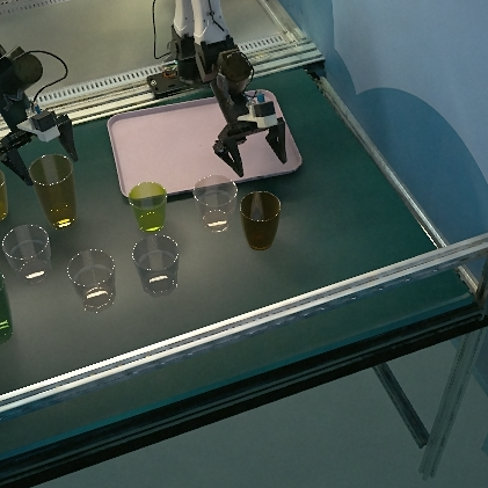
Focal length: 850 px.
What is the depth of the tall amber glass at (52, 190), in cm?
171.1
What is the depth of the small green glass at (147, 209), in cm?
166.6
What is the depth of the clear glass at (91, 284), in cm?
153.5
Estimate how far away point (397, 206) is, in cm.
167.6
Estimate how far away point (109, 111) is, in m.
1.91
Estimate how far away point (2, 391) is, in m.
1.42
